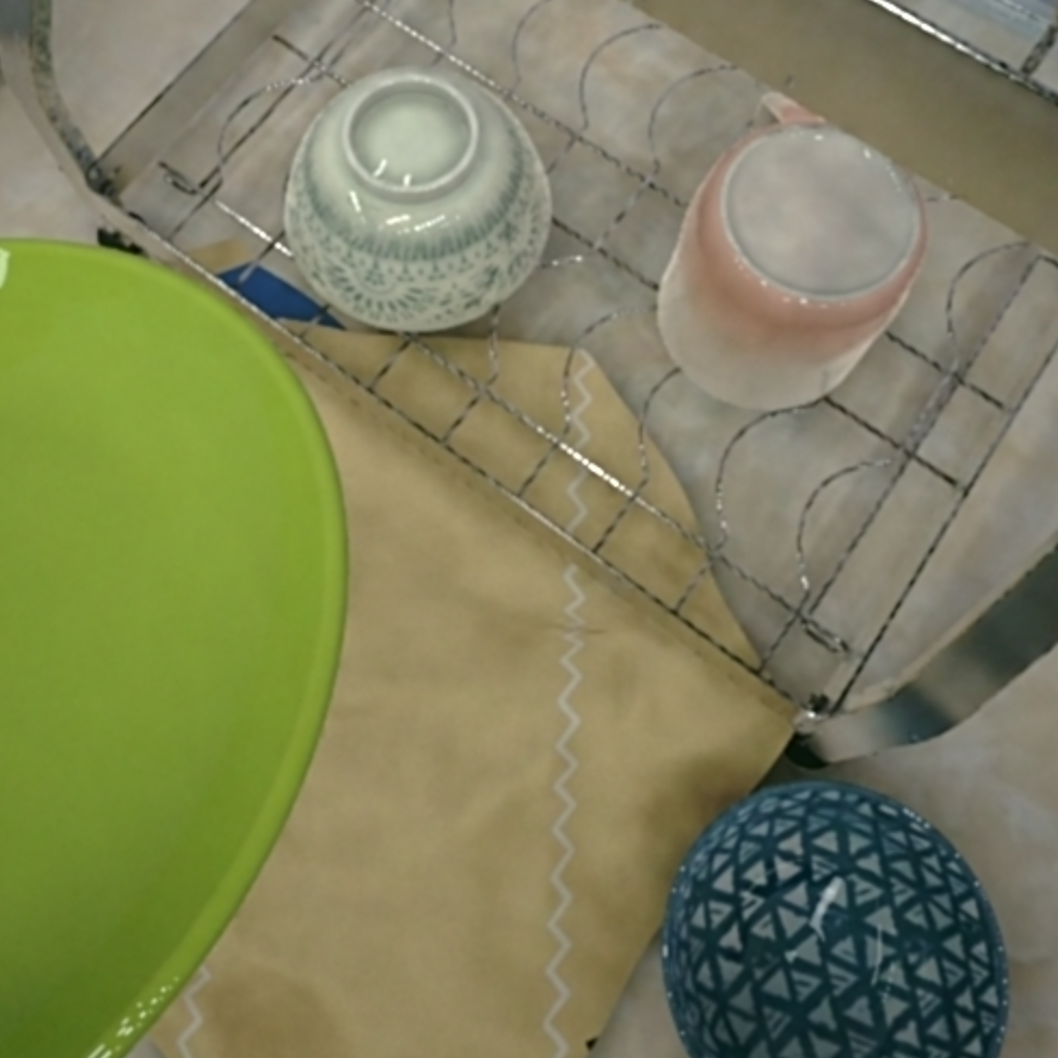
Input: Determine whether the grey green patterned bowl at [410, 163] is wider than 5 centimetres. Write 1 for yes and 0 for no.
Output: 1
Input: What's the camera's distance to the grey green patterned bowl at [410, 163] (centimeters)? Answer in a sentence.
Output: The distance between the lens and the grey green patterned bowl at [410, 163] is 45.8 centimetres.
